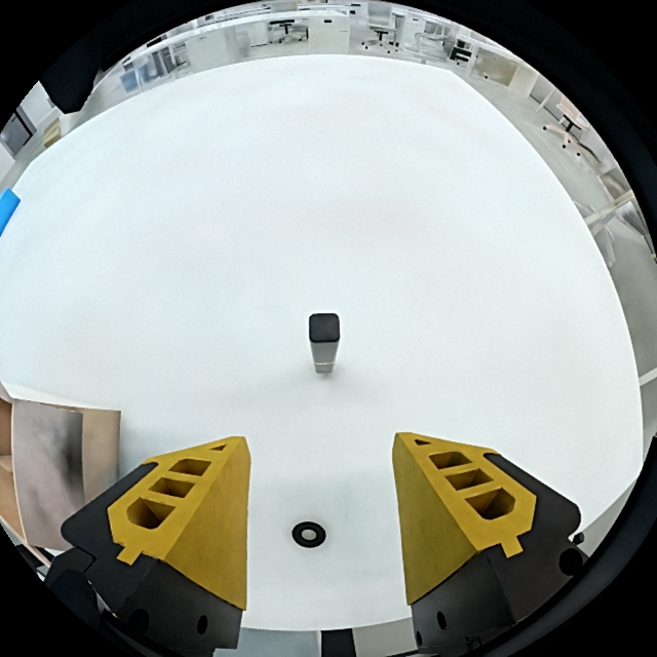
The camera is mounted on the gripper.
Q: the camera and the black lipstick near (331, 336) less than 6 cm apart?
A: no
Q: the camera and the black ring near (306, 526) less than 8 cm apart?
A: no
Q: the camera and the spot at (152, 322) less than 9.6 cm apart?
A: no
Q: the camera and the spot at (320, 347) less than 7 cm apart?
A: no
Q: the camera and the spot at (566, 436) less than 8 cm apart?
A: no
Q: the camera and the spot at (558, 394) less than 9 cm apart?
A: no
